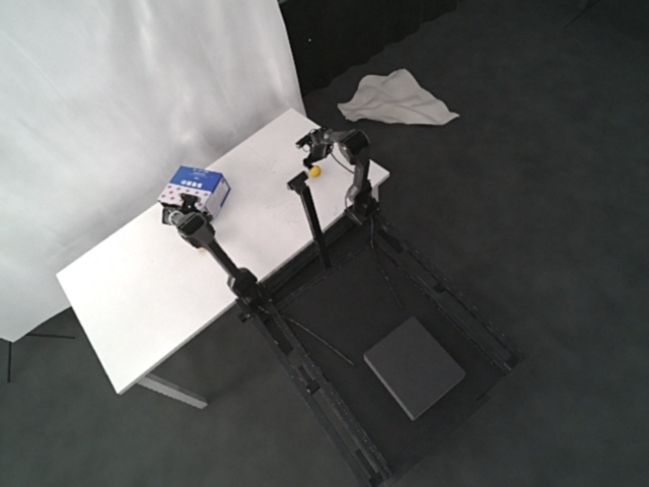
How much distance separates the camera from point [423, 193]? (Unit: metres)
2.70 m
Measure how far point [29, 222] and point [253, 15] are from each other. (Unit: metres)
1.44 m
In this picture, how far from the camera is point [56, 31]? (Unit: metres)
1.49 m
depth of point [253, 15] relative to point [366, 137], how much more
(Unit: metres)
0.52 m
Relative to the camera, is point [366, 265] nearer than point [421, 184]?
yes
